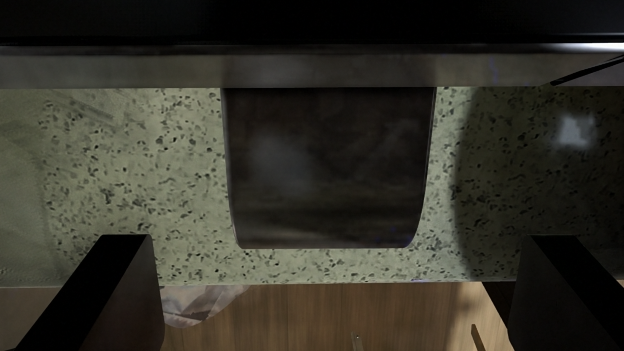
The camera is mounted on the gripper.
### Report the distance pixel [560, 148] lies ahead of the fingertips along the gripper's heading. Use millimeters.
250 millimetres

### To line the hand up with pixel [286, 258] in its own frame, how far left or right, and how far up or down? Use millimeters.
22 millimetres to the left / 156 millimetres down

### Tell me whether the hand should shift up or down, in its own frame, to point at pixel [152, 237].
Down

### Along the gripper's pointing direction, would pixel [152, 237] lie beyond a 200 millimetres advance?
Yes

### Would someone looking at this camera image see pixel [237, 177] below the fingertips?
No

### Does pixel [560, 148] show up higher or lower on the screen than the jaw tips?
Higher

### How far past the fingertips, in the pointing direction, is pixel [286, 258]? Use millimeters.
248 millimetres

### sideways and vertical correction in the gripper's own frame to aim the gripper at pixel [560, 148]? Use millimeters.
164 millimetres to the right / 71 millimetres down

